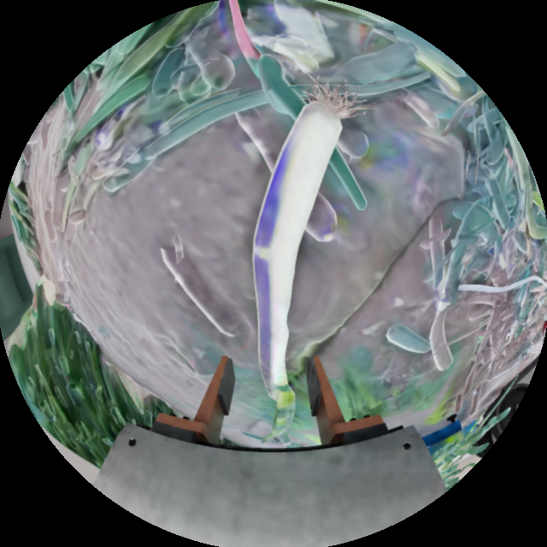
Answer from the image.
Input: Which object has the greater depth, the point at (299, 127) or the white plastic strip seen at (461, 286)?
Output: the white plastic strip seen at (461, 286)
Input: The point at (296, 207) is how far from the camera?
Output: about 12.4 cm
Input: At what distance from the camera does the point at (328, 233) appear?
Output: about 15.2 cm
Input: Can you tell if the point at (300, 67) is closer to the camera than the point at (84, 184)? (yes/no)
Output: yes
Input: which one closer to camera, the point at (291, 203) or the point at (268, 264)?
Output: the point at (291, 203)
Input: What's the distance to the leek seen at (279, 238) from the camera position?
Output: about 13.9 cm
Input: The leek seen at (279, 238) and the white plastic strip seen at (461, 286): distance?
Output: about 20.4 cm
